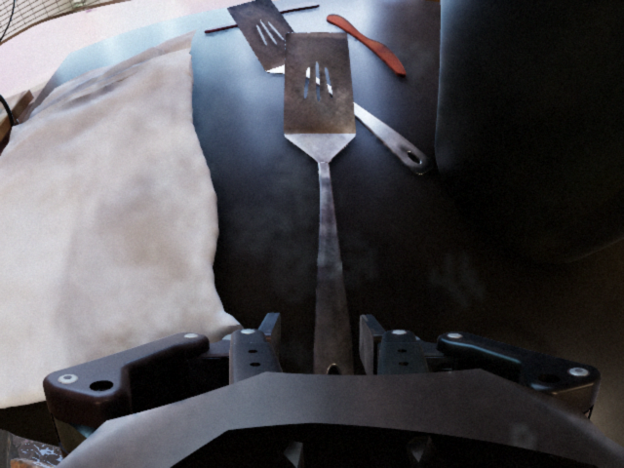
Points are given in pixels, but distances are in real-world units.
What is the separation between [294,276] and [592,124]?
16.1cm

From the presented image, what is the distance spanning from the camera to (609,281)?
170mm

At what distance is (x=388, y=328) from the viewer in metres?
0.162

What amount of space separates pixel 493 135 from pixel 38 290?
0.278 m

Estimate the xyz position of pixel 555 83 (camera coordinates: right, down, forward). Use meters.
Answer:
(0.090, -0.056, 0.087)

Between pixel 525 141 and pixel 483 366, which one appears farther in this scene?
pixel 525 141

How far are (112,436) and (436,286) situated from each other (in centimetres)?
17.8

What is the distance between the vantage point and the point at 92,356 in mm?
132

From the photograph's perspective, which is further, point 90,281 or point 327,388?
point 90,281

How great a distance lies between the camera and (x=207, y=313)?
14.5 cm

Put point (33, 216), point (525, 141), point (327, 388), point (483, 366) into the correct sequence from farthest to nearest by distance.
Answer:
point (33, 216), point (525, 141), point (483, 366), point (327, 388)

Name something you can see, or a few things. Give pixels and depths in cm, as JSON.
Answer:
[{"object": "slotted metal spatula", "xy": [276, 61], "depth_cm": 29.2}, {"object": "orange knife", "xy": [385, 52], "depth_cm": 30.9}]

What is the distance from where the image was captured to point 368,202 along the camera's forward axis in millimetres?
205

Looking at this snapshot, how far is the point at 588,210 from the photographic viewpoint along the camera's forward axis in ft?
0.378

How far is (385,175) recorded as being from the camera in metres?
0.217

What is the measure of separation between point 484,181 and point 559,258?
0.257 ft

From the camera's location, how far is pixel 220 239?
7.49 inches

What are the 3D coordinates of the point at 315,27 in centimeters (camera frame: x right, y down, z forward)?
(0.4, -26.3, 35.5)
